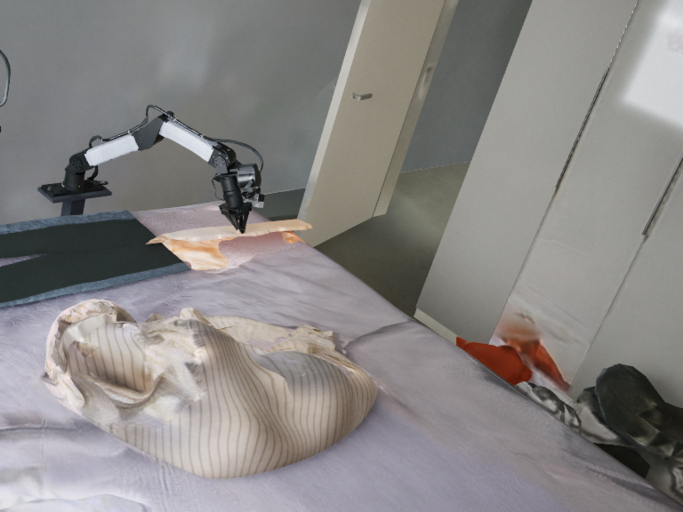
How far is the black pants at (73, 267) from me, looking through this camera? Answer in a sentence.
The distance between the lens and the black pants at (73, 267) is 7.8ft.
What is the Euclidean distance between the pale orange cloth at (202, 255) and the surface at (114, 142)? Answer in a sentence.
The segment joining the pale orange cloth at (202, 255) and the surface at (114, 142) has a length of 1.5ft.
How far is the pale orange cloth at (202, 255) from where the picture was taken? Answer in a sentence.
The image puts the pale orange cloth at (202, 255) at a depth of 8.8ft.
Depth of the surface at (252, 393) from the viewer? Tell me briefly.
The surface at (252, 393) lies at roughly 6.3ft from the camera.
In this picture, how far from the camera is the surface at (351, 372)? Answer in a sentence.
The camera's distance to the surface at (351, 372) comes out to 7.2ft.
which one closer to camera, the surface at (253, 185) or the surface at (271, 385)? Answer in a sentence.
When the surface at (253, 185) and the surface at (271, 385) are compared by distance to the camera, the closer is the surface at (271, 385).
